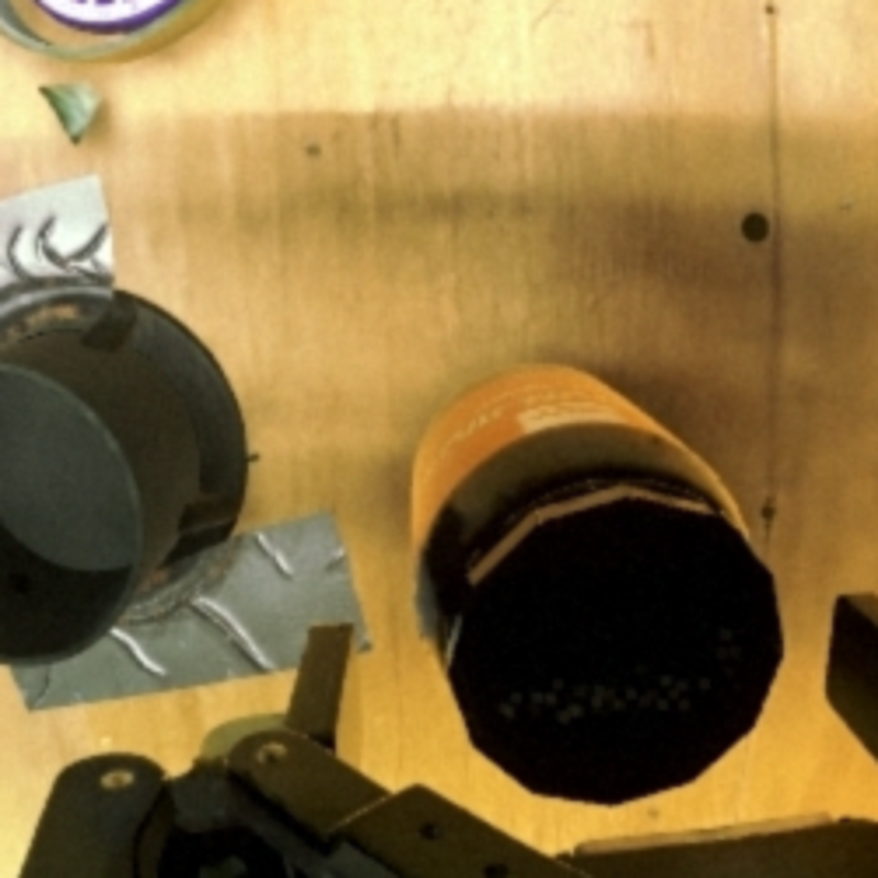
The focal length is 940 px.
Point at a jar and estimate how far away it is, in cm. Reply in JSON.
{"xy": [547, 540], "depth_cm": 16.1}
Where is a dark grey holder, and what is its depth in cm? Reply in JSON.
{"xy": [54, 543], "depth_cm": 27.7}
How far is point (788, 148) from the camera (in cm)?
26.5
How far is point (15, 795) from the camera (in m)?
0.303
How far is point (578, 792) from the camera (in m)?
0.165
